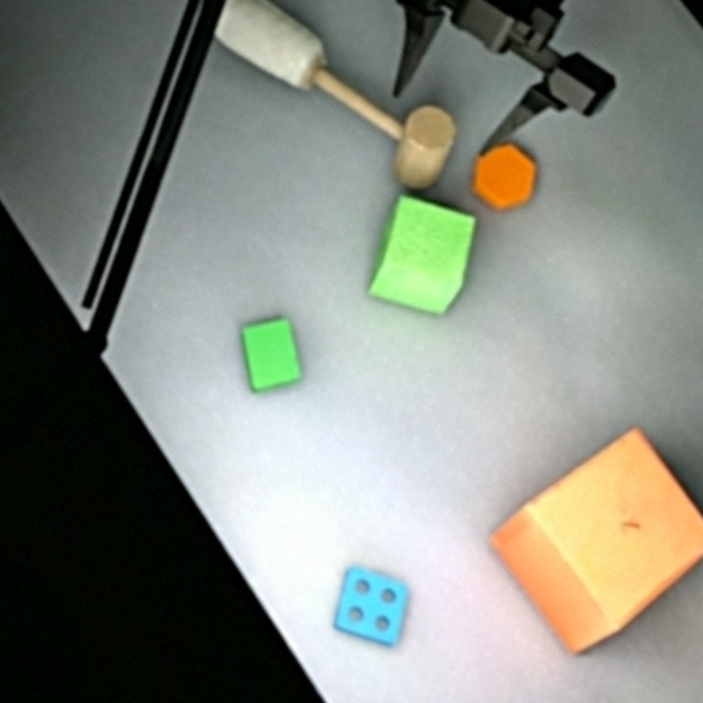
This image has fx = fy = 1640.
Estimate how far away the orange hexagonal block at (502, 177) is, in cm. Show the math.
True size: about 5.3 cm
Opposite edges: (499, 208), (507, 146)
Size in the image = sqrt((507 - 499)^2 + (208 - 146)^2) = 63 px
Depth = focal length * true size / size in the image = 1640 * 5.3 / 63 = 138.0 cm
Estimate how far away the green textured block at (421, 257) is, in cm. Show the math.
True size: about 8.2 cm
Opposite edges: (409, 305), (436, 206)
Size in the image = sqrt((436 - 409)^2 + (305 - 206)^2) = 103 px
Depth = focal length * true size / size in the image = 1640 * 8.2 / 103 = 130.6 cm
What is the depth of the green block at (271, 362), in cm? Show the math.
True size: about 4.9 cm
Opposite edges: (263, 323), (276, 387)
Size in the image = sqrt((276 - 263)^2 + (387 - 323)^2) = 65 px
Depth = focal length * true size / size in the image = 1640 * 4.9 / 65 = 123.6 cm
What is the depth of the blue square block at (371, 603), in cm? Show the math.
True size: about 4.6 cm
Opposite edges: (363, 637), (379, 575)
Size in the image = sqrt((379 - 363)^2 + (637 - 575)^2) = 64 px
Depth = focal length * true size / size in the image = 1640 * 4.6 / 64 = 117.9 cm
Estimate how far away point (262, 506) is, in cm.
119.0
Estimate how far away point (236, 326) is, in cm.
124.0
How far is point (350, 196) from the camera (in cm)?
129.7
